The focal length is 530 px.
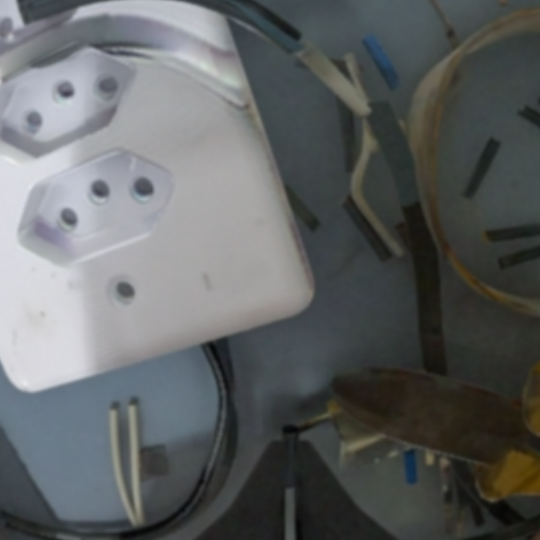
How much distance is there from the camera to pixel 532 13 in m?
0.105

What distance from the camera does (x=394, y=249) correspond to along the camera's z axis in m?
0.138

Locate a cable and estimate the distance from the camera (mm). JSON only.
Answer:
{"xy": [409, 201], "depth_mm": 128}

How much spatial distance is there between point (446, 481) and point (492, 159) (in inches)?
3.97

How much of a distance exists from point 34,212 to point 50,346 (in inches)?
1.18

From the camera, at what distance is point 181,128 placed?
0.098 metres

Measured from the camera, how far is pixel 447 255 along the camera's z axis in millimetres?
121

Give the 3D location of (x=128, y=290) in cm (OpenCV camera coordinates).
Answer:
(-3.0, 0.4, 10.9)

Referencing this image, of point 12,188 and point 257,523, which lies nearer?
point 257,523

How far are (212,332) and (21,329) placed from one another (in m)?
0.044

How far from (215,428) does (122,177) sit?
3.17 inches

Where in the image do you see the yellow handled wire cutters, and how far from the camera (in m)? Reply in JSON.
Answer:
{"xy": [415, 407], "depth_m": 0.134}

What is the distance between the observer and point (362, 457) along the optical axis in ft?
0.489

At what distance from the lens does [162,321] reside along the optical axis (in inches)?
4.25

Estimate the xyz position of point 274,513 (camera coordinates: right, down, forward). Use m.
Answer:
(0.001, 0.034, 0.069)

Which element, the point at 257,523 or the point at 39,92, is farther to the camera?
the point at 39,92

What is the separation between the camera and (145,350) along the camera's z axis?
11.0cm

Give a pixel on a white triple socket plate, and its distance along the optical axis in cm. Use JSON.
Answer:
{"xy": [98, 127], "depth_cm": 10.6}

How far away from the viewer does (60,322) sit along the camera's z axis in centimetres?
10.9

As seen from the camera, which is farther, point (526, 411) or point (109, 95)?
point (526, 411)
